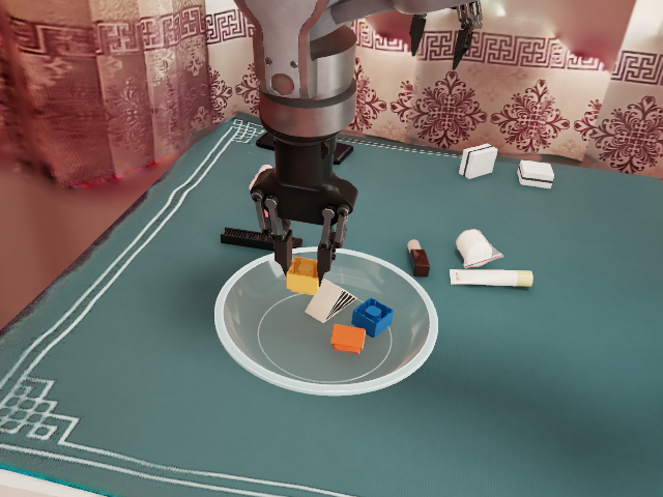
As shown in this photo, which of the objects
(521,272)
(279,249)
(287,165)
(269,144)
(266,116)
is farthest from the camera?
(269,144)

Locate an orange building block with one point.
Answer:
(342, 343)

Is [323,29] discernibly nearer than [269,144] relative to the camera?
Yes

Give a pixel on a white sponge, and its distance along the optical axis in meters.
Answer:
(472, 166), 0.939 meters

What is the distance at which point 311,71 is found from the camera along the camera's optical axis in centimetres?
37.3

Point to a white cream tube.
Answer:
(489,275)

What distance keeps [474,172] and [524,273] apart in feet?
1.015

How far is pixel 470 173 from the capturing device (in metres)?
0.946

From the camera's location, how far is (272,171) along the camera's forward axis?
48.7 centimetres

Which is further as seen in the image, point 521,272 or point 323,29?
point 521,272

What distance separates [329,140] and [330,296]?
0.224 meters

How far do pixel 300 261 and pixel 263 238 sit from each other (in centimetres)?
16.2

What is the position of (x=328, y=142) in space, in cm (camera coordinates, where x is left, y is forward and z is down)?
(0.2, 44.2, -8.4)

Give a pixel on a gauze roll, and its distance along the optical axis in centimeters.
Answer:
(472, 245), 71.3 centimeters

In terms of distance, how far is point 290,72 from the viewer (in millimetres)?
362

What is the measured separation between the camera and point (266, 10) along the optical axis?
337 mm

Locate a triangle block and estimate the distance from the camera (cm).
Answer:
(327,301), 61.8 cm

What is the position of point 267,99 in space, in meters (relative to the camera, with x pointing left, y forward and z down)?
(0.046, 0.407, -0.108)

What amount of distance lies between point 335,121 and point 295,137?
0.104 ft

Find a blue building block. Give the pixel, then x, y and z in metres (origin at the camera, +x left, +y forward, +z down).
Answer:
(362, 316), at (-0.032, 0.591, 0.072)

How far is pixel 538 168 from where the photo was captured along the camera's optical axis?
3.117 feet

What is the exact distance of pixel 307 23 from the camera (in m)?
0.339

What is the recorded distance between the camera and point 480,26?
0.839 m
